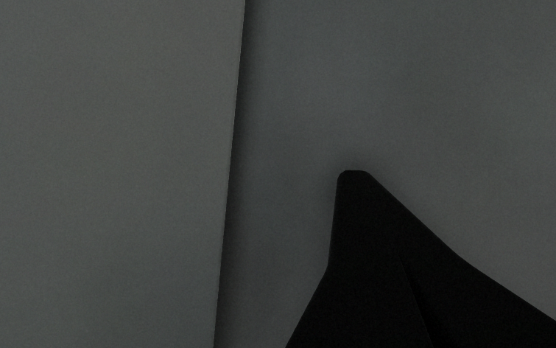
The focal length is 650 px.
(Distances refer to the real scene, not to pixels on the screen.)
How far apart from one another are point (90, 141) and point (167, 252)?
0.02 metres

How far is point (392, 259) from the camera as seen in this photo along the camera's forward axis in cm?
7.4

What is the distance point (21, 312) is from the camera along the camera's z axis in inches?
3.64

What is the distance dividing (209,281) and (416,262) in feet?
0.13

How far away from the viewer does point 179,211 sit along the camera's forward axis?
0.324 ft

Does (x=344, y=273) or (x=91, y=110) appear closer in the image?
(x=344, y=273)

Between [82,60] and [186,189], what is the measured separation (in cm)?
2.5

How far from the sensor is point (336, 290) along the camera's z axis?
0.07 meters

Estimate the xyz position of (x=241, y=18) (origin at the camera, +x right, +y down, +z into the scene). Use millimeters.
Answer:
(-6, -24, 100)

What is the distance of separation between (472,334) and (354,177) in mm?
44

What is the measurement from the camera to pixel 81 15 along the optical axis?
0.305 ft

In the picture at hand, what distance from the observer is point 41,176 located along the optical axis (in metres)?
0.09

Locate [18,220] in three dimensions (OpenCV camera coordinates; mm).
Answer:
(-37, 7, 92)

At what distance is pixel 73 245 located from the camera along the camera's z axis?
94 millimetres

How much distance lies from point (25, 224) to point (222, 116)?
0.109ft

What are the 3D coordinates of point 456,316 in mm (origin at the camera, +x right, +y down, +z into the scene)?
(17, 13, 62)

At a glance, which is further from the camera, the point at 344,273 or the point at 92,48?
the point at 92,48

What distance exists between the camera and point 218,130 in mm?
100

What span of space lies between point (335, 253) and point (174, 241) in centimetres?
3.2

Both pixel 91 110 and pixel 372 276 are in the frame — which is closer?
pixel 372 276

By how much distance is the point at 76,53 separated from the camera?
0.09 metres
